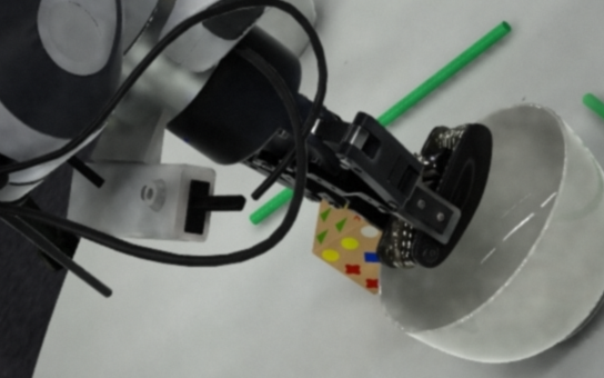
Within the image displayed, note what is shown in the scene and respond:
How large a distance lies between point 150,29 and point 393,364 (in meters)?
0.379

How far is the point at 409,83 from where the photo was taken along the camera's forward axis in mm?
1950

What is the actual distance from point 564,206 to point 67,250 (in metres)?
1.562

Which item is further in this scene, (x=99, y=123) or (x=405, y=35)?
(x=405, y=35)

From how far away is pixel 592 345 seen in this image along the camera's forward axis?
162.3cm

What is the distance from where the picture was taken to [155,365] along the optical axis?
201.9 centimetres

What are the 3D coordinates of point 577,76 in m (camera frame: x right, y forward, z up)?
(0.171, 1.787, 0.070)

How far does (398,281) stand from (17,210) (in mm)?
345

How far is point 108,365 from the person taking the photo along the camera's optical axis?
207.6cm

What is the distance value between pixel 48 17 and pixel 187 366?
0.625 metres

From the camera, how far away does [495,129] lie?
1.679 metres

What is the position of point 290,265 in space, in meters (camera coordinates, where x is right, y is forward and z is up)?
(-0.008, 1.945, -0.051)

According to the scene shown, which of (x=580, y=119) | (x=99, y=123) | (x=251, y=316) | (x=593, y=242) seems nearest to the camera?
(x=99, y=123)

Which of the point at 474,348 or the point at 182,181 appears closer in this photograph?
the point at 182,181

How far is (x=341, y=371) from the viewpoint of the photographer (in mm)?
1819

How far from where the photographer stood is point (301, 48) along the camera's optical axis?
209.2 cm

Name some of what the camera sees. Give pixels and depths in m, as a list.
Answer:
- green straw (449, 72): 1.904 m

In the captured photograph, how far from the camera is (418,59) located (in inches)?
77.12
